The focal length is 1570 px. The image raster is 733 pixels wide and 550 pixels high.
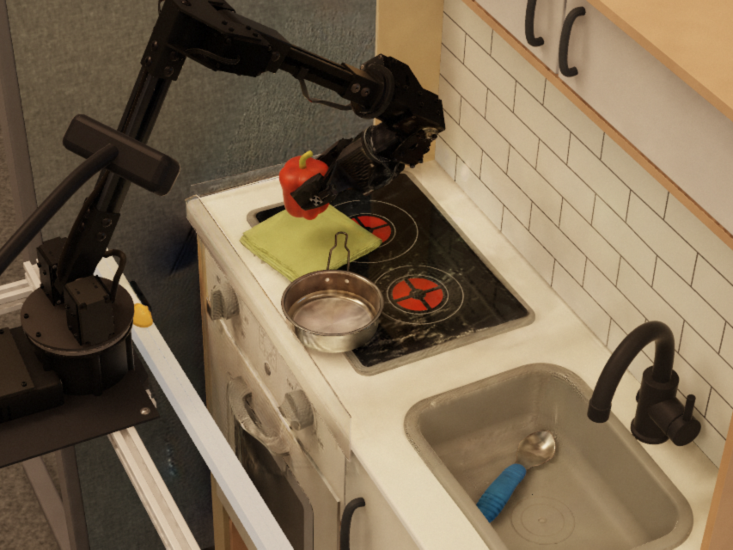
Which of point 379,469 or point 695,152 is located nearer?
point 695,152

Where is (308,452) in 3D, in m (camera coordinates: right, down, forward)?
(-0.057, 0.175, 1.550)

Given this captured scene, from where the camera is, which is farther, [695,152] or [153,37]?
[153,37]

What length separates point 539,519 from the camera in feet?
4.671

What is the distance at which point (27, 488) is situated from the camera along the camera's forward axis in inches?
89.21

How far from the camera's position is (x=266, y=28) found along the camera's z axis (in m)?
1.320

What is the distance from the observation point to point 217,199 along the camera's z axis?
1678 mm

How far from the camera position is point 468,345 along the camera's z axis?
1.507 metres

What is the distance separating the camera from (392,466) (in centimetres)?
138.0

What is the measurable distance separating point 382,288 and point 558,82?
0.324 meters

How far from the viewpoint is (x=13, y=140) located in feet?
5.597

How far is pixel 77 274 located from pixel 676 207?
0.513 m

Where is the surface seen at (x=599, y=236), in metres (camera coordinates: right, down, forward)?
(0.217, -0.036, 1.466)

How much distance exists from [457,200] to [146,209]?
38.4cm

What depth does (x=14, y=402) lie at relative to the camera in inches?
53.19

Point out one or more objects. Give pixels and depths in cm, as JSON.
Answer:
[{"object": "silver pot", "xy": [332, 296], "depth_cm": 154.9}, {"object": "gray stove knob", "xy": [292, 409], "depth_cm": 150.3}, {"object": "tap lever", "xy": [681, 436], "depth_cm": 136.4}, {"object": "blue-handled spoon", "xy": [534, 446], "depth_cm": 149.3}]

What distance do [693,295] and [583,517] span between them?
0.233 metres

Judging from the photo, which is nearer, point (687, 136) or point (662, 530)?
point (687, 136)
